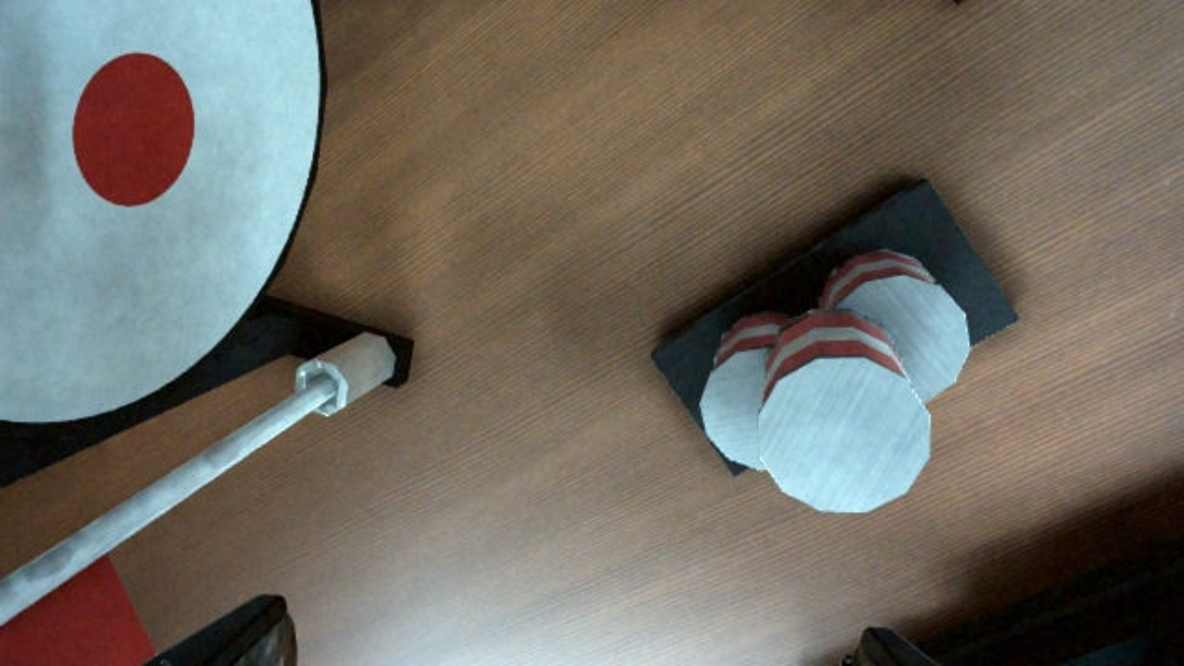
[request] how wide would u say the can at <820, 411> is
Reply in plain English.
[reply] Looks like 40 millimetres.
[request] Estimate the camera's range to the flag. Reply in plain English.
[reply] Roughly 199 millimetres.
